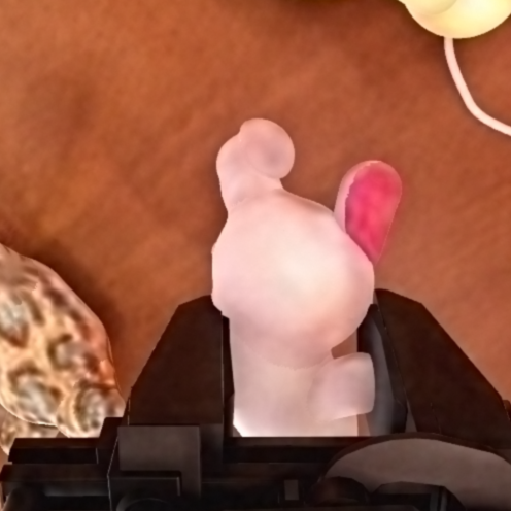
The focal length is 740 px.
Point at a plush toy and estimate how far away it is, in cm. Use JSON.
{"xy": [280, 290], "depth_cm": 13.7}
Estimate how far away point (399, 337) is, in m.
0.136
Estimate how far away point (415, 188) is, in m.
0.186
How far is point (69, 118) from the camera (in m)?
0.180
